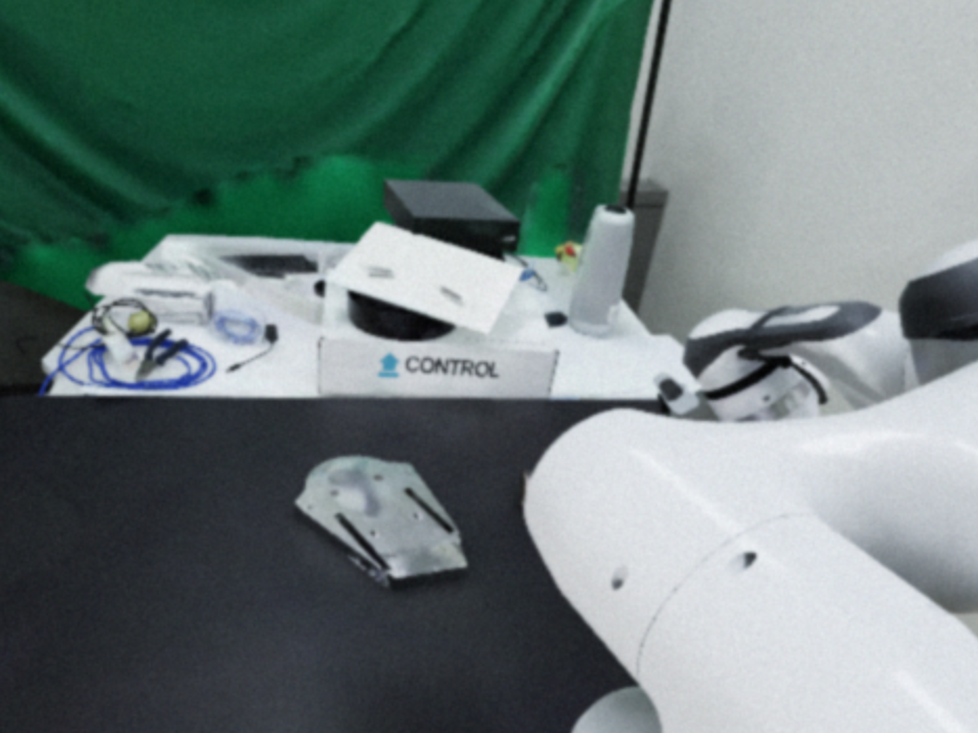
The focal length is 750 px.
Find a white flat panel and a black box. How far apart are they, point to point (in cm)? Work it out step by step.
White flat panel: at (401, 273), depth ~ 133.9 cm
Black box: at (493, 231), depth ~ 144.3 cm
Gap in the image plane ~ 20.3 cm
Depth gap = 144.3 - 133.9 = 10.4 cm
Total distance = sqrt(gap in the image plane**2 + depth gap**2) = sqrt(20.3**2 + 10.4**2) = 22.8 cm
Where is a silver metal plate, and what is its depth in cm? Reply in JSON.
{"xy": [409, 518], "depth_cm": 101.1}
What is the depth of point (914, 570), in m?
0.357
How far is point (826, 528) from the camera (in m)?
0.316
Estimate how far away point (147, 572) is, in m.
0.920
